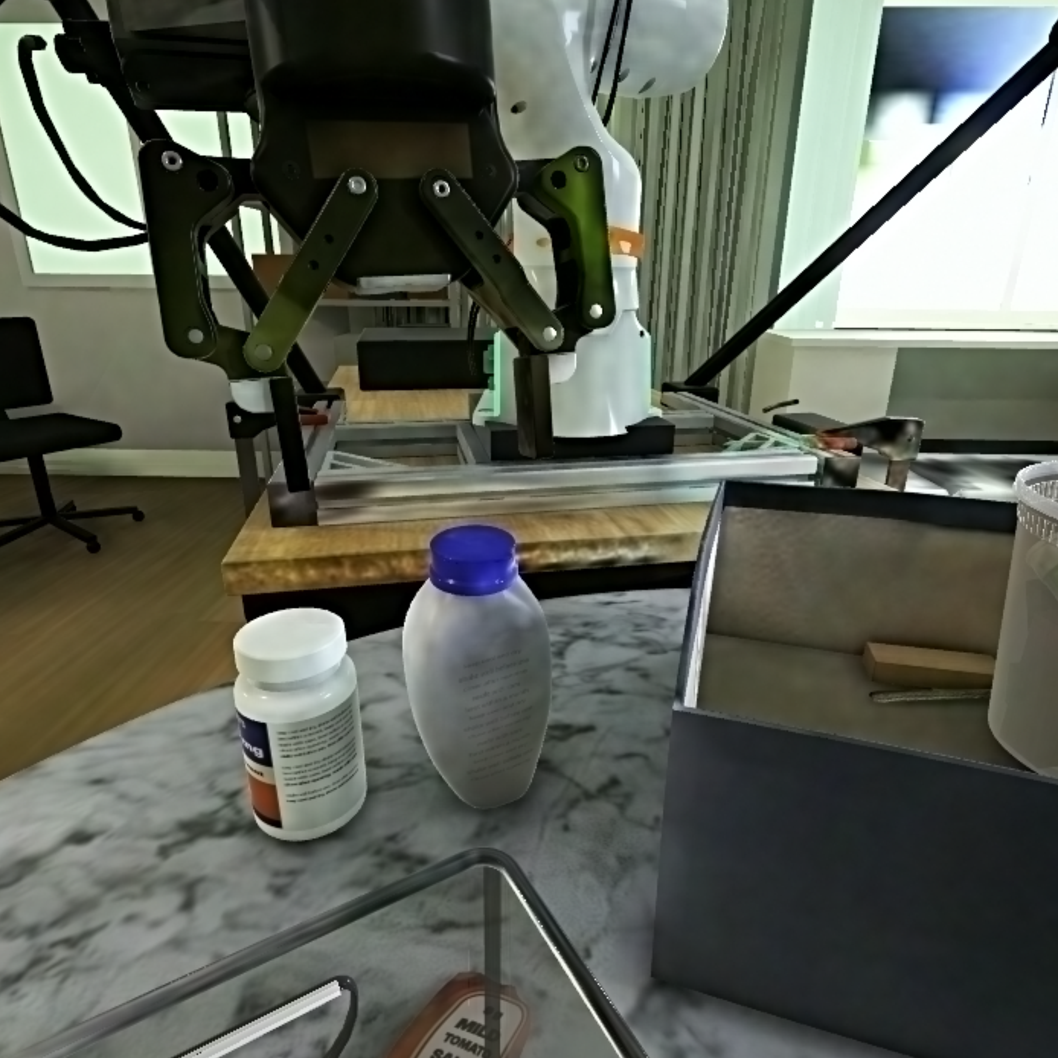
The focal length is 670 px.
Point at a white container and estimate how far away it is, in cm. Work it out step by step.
Location: (502, 642)
Edge pixels: (408, 693), (551, 691)
Span in the image = √((551 − 408)² + (693 − 691)²) = 143 px
Real span ≈ 6.6 cm
Depth = focal length × real span / span in the image = 670 × 6.6 / 143 = 30.9 cm
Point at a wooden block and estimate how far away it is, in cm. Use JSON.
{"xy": [909, 663], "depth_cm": 42.0}
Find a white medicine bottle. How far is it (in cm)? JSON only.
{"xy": [311, 773], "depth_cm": 29.4}
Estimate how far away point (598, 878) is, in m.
0.289
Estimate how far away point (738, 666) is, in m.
0.442
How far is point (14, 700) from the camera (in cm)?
165.3
